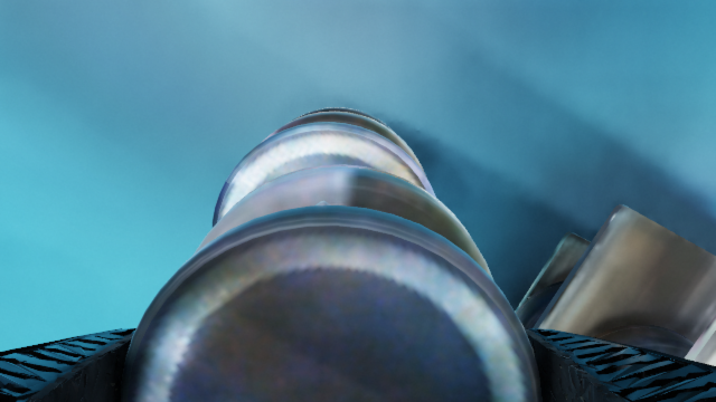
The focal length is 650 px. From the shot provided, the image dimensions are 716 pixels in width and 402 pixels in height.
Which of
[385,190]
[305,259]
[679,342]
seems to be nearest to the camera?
[305,259]

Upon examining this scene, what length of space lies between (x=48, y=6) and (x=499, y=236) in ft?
0.629

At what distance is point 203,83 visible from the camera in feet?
0.801

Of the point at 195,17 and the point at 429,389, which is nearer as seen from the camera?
the point at 429,389

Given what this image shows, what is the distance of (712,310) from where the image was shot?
21.2 centimetres

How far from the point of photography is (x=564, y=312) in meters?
0.212

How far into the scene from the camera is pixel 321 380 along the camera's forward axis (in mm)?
91

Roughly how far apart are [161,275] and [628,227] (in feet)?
0.575

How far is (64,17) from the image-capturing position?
23.9cm

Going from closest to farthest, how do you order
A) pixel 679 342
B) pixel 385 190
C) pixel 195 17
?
1. pixel 385 190
2. pixel 679 342
3. pixel 195 17

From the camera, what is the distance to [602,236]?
8.11 inches

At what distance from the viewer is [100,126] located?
24.7 centimetres

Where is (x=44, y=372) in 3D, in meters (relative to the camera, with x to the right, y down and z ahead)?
(-0.040, 0.022, 0.083)

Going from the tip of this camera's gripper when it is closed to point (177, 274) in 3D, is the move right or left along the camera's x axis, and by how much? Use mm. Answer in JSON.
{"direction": "left", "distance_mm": 21}

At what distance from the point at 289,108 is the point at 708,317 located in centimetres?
16.3

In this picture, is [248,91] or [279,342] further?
[248,91]

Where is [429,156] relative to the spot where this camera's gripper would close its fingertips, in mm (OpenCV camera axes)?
(31, -43, 131)

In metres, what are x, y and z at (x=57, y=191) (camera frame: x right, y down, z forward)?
(-0.118, -0.004, 0.253)

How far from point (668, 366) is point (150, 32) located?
0.697ft

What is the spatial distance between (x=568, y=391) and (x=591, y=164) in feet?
0.595

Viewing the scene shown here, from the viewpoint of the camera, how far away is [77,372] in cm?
8.3

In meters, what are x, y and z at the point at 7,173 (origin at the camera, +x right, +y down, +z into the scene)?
(-0.137, -0.011, 0.251)

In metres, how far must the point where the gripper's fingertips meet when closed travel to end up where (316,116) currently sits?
0.090

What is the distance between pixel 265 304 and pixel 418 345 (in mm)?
22

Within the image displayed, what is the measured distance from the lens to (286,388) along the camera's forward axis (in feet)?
0.301

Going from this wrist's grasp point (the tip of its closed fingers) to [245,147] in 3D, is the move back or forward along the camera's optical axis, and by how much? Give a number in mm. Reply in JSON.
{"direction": "forward", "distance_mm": 130}

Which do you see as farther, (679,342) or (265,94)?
(265,94)
